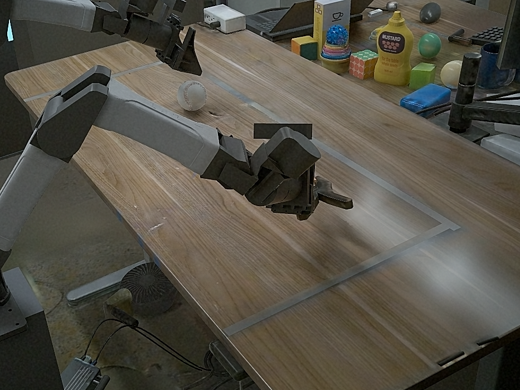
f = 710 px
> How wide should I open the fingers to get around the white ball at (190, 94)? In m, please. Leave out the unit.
0.07
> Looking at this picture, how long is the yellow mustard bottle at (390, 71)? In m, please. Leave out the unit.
0.19
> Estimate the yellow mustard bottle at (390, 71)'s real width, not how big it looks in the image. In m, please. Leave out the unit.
0.09
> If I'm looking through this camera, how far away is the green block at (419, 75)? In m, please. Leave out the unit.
1.84
